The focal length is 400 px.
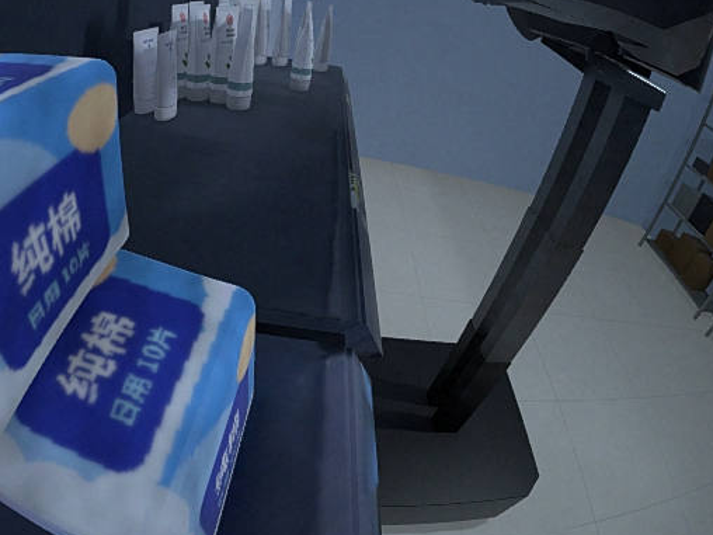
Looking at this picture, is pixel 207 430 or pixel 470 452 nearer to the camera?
pixel 207 430

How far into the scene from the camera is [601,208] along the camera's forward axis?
642mm

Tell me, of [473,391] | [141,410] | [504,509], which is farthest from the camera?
[504,509]

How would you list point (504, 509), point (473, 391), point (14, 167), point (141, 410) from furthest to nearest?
point (504, 509), point (473, 391), point (141, 410), point (14, 167)

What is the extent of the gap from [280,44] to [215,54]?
0.36 meters

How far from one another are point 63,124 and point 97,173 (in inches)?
1.11

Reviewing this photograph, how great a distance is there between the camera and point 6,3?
179 millimetres

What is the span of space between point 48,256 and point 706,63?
1.927 ft

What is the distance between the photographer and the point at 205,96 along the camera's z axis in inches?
21.98

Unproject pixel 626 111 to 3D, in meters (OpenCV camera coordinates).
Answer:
(0.451, -0.254, 0.523)

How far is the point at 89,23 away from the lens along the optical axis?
1.025 ft

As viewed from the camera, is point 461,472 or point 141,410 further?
point 461,472

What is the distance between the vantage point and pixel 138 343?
0.12 metres

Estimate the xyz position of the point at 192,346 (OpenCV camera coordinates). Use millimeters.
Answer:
(-53, 26, 121)

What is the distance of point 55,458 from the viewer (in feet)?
0.26

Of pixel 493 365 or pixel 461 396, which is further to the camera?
pixel 461 396

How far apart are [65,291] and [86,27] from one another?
39.5 cm

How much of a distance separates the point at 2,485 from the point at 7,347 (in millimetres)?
40

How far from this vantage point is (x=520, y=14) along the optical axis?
64.5 centimetres

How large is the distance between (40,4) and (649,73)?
0.74 m

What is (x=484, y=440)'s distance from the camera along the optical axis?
111.6 cm

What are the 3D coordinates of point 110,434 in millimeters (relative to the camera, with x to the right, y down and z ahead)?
(-68, 47, 89)

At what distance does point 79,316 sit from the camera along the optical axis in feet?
0.38
